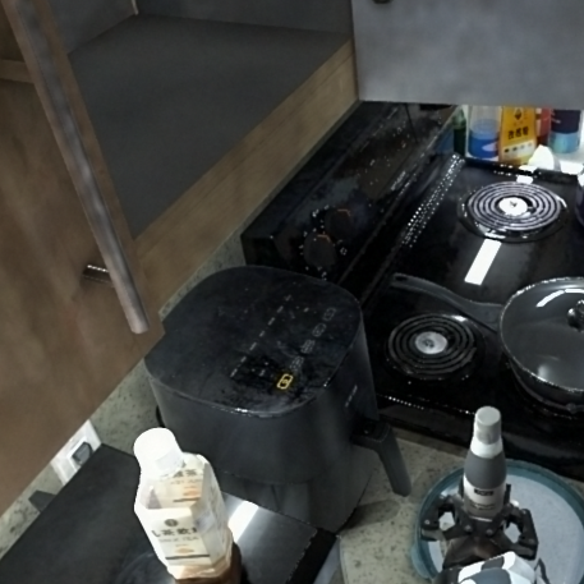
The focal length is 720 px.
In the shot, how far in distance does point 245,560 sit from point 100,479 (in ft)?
0.680

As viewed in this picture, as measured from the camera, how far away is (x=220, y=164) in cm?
58.4

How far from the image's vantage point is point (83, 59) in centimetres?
77.9

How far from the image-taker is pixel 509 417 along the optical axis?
1088mm

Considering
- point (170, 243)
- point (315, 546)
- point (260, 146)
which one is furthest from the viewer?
point (315, 546)

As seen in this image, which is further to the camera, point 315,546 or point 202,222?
point 315,546

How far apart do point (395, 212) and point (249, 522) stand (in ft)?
2.657

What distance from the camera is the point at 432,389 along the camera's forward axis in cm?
115.4

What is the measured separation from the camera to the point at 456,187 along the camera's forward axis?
159.7 centimetres

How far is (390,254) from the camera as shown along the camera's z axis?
4.625 ft

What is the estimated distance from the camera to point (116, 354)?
490 mm

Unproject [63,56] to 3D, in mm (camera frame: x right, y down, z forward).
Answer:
(-120, -124, 400)

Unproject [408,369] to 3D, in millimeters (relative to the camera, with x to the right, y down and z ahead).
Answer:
(196, 131, 1180)

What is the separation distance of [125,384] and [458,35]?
2.006 feet

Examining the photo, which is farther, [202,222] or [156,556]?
[156,556]

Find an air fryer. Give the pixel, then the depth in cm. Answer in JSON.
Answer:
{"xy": [317, 504], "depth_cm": 96.6}

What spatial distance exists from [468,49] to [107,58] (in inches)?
14.49

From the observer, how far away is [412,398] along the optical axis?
3.700ft
